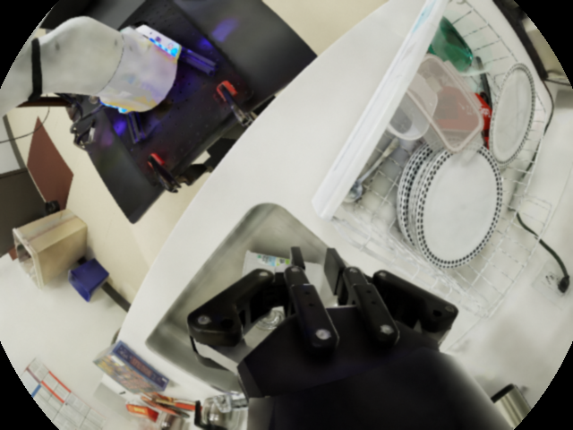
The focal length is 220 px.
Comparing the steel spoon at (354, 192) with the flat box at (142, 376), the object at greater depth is the flat box.
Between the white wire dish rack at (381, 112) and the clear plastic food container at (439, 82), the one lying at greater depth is the clear plastic food container.
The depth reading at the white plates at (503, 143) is 0.295 meters.
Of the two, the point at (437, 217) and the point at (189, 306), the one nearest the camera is the point at (437, 217).
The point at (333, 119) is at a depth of 0.351 meters.
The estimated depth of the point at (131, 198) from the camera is 0.447 meters.
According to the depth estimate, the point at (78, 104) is 0.222 meters from the camera.
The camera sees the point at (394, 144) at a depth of 0.350 meters.
